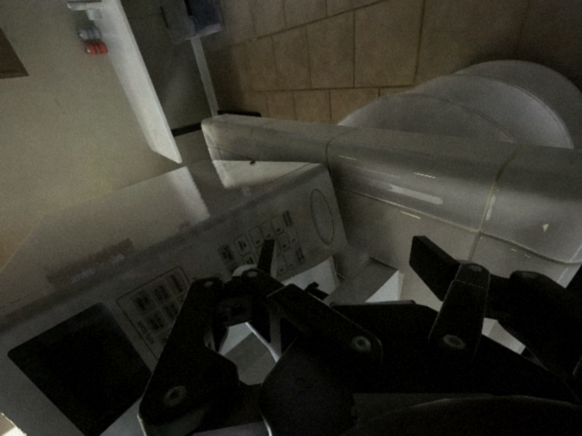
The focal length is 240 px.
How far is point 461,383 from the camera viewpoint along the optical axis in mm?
64

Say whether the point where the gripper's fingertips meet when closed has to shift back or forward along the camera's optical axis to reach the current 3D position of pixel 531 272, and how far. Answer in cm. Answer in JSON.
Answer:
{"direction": "back", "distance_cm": 6.4}

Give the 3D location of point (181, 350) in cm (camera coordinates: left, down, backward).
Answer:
(3.3, 4.0, -7.4)

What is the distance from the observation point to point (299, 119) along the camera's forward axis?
1.613 meters

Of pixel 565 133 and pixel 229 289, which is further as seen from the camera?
pixel 565 133

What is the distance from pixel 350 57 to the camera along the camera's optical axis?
116.7cm

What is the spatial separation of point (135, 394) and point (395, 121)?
588 mm

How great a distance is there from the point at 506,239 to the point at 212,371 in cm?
21.4

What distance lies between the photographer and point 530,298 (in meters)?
0.102

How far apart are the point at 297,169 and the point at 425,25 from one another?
40.65 inches

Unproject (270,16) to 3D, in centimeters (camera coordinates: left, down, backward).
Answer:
(11.9, -117.0, -142.2)

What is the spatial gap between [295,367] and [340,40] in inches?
56.41

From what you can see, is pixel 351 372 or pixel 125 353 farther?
pixel 125 353

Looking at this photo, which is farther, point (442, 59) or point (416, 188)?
point (442, 59)

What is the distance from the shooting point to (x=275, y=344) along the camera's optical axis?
0.324ft

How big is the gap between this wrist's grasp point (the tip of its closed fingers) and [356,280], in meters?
0.098

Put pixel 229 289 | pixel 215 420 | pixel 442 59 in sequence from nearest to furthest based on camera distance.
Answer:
pixel 215 420
pixel 229 289
pixel 442 59

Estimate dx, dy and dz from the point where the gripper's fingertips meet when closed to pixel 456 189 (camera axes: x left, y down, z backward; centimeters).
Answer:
(-9.3, -3.9, -1.7)

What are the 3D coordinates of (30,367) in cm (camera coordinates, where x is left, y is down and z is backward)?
(14.9, 8.6, -14.0)

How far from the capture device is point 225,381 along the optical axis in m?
0.064

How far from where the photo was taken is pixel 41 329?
0.463ft

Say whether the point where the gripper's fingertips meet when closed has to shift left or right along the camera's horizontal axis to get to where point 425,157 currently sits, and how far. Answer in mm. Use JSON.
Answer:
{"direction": "right", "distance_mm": 76}

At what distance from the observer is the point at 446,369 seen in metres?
0.067

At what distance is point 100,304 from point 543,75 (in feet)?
3.585

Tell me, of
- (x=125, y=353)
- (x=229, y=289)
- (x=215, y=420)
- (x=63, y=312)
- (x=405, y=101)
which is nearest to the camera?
(x=215, y=420)

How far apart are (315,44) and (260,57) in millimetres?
512

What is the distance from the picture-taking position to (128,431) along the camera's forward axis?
0.684 feet
